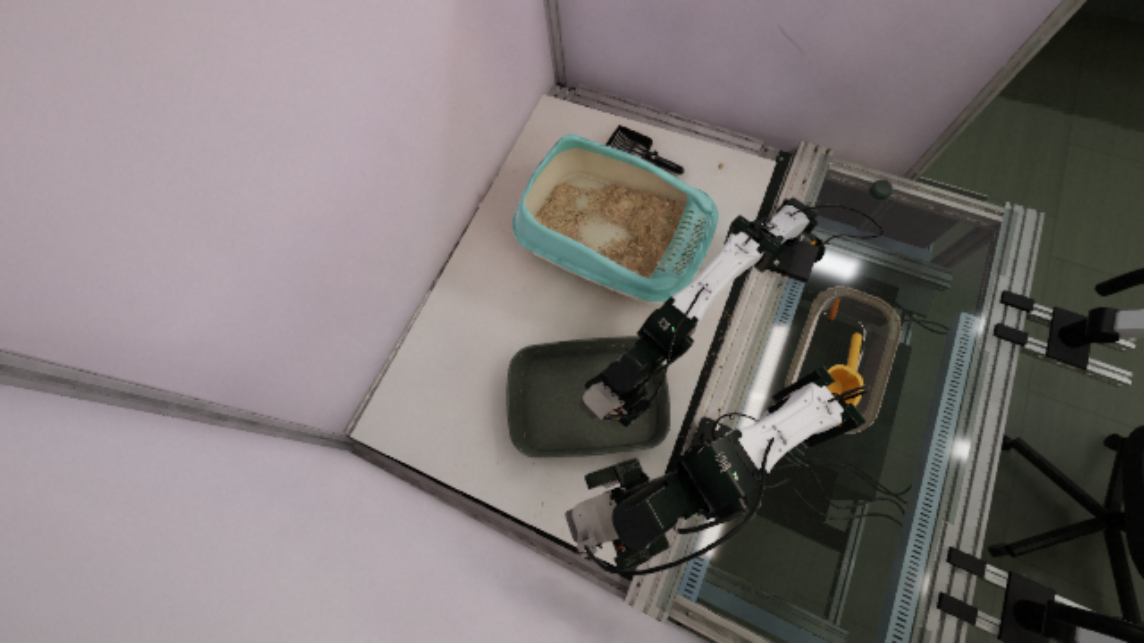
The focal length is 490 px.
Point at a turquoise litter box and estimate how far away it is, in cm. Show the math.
Location: (556, 175)
Edges: (531, 178), (702, 263)
Span in pixels = √((702 - 531)² + (263 - 178)²) = 191 px
Actual span ≈ 48.5 cm
Distance from the camera = focal length × actual span / span in pixels = 490 × 48.5 / 191 = 124.4 cm
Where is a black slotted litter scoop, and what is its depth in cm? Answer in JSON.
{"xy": [628, 134], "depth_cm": 138.6}
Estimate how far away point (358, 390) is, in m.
1.17
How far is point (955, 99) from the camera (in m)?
1.07
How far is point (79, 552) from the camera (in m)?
0.30
